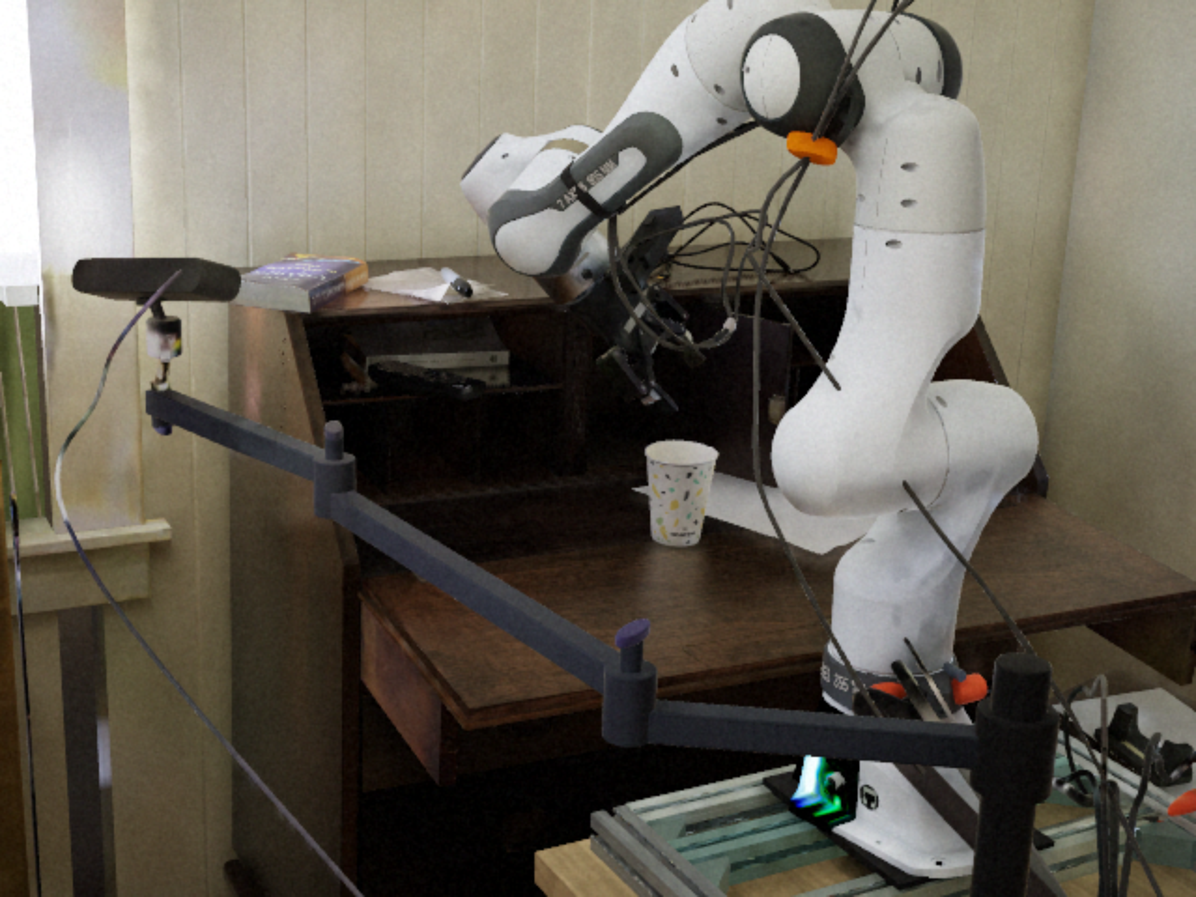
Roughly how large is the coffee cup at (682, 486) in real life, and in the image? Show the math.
True span ≈ 13.4 cm
Edge pixels: (682, 441), (682, 547)
Span in pixels = 547 - 441 = 106 px
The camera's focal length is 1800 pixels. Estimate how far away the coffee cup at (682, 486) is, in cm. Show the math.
Distance from the camera = focal length × true span / span in pixels = 1800 × 13.4 / 106 = 227.5 cm
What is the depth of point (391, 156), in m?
2.476
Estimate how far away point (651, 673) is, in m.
1.065
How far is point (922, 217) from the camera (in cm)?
147.1
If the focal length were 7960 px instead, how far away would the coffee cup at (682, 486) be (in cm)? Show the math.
Distance from the camera = focal length × true span / span in pixels = 7960 × 13.4 / 106 = 1006.3 cm
